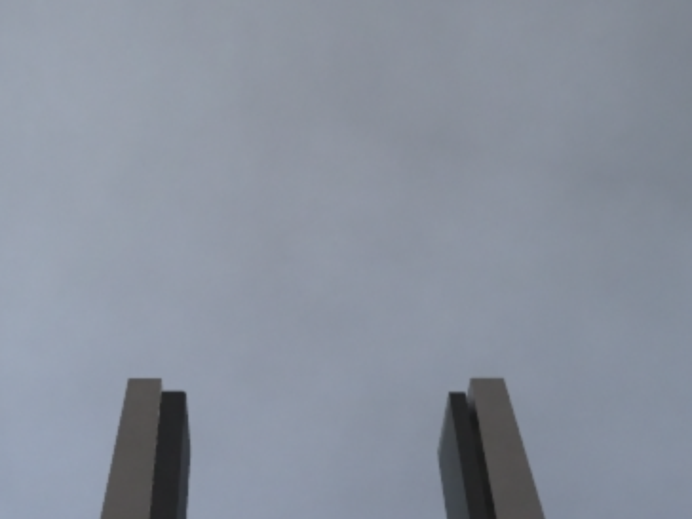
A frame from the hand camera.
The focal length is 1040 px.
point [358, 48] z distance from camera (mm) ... 245
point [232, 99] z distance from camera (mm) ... 253
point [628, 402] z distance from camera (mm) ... 253
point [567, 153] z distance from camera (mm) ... 242
